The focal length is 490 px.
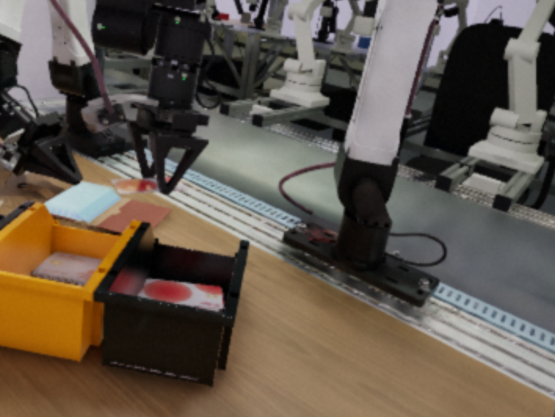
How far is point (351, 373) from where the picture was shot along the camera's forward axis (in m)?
0.50

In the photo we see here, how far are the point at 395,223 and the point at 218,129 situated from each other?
0.54 metres

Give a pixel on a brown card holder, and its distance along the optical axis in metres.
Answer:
(107,207), 0.711 metres

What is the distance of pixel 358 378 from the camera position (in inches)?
19.66

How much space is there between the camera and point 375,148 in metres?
0.57

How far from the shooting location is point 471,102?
224.9 centimetres

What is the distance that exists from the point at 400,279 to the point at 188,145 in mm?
307

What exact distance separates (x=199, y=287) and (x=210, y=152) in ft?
1.71

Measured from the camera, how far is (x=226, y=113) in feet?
4.39

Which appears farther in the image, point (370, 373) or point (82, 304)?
point (370, 373)

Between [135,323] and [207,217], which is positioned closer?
[135,323]

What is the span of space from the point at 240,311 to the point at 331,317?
0.10 metres

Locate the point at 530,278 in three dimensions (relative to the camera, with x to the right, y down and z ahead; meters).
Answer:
(0.371, 0.099, 0.768)

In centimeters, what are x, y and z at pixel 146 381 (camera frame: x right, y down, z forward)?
(-11.6, 15.1, 44.2)

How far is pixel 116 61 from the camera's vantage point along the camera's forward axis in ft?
5.53

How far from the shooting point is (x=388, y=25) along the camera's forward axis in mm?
523

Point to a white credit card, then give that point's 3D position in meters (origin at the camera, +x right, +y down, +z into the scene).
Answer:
(79, 267), at (-0.222, 0.064, 0.543)

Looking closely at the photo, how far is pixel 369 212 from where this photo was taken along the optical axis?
0.59m

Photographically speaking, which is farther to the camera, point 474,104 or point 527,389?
point 474,104

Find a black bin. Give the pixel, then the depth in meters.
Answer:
(152, 342), 0.433 meters
